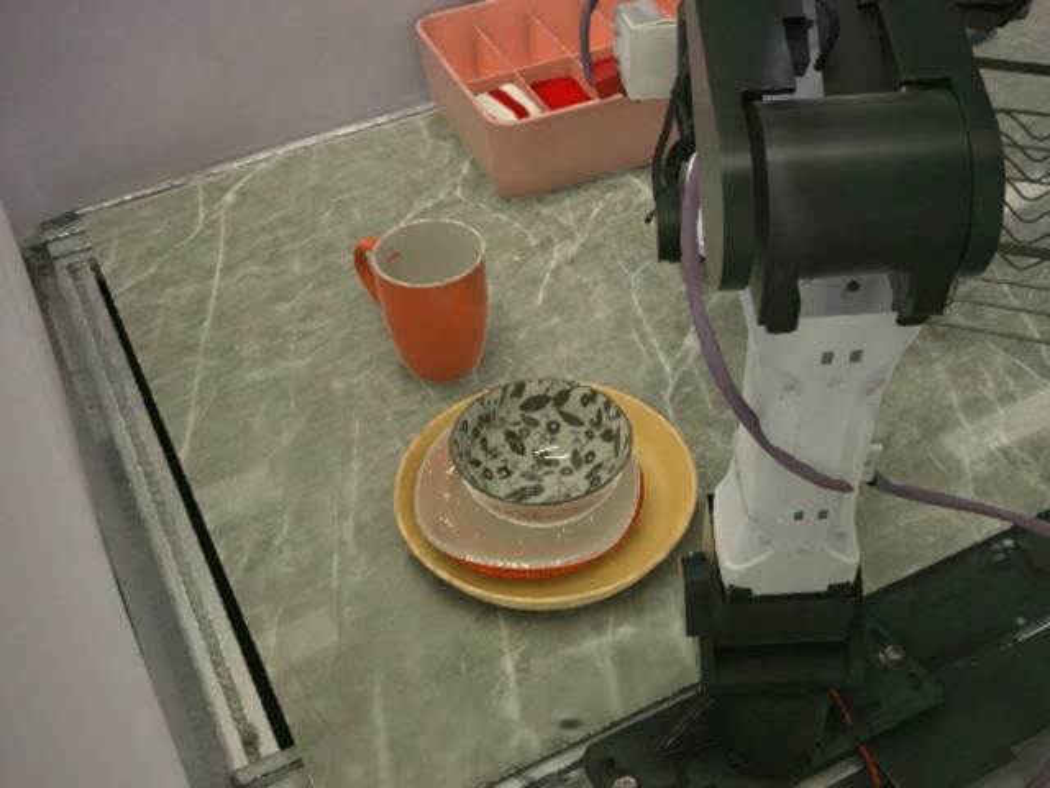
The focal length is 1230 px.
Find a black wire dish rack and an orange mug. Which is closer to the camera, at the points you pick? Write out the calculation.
Black wire dish rack: at (1003, 248), depth: about 83.3 cm
Orange mug: at (424, 263), depth: about 94.0 cm
Depths: 83.3 < 94.0
Closer: black wire dish rack
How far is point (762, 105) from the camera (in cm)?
41.1
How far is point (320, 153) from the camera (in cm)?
119.5
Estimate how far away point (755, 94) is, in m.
0.416
